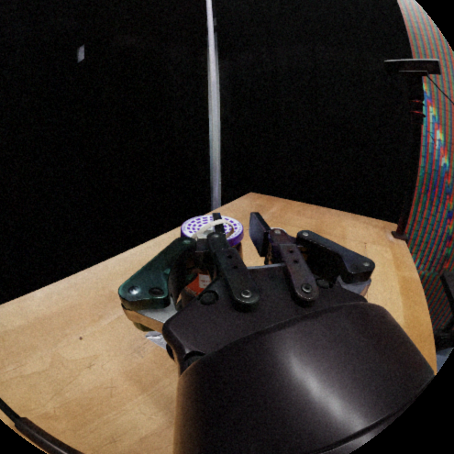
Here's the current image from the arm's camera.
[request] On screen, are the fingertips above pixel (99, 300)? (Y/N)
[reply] Y
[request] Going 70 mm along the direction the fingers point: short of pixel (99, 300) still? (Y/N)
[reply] N
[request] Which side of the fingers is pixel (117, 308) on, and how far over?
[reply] 149 mm left
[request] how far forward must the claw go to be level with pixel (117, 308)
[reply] 36 mm
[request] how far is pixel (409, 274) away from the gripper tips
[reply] 433 mm
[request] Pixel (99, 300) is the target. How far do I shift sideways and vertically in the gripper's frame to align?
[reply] 184 mm left; 159 mm down
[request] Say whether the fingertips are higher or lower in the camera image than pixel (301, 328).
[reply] higher
